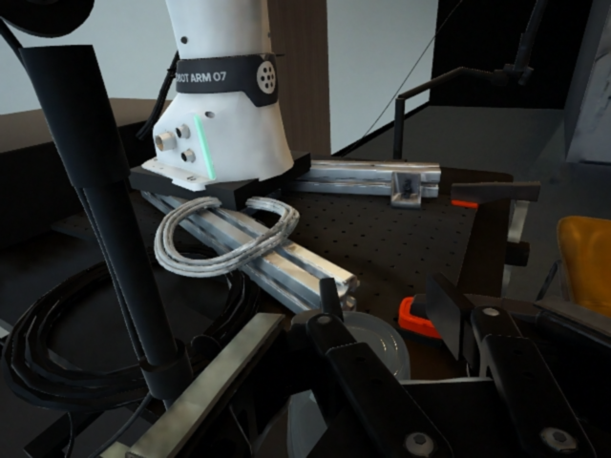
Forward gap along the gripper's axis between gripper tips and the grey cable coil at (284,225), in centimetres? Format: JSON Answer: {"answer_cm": 17}
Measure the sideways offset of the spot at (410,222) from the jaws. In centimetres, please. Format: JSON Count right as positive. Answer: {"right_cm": 10}
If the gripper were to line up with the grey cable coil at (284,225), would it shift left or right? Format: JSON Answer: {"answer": "left"}
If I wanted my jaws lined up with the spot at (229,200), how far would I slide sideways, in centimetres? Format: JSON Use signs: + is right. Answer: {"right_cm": -12}
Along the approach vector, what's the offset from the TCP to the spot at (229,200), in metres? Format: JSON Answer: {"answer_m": 0.25}
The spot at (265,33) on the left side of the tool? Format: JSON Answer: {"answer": true}
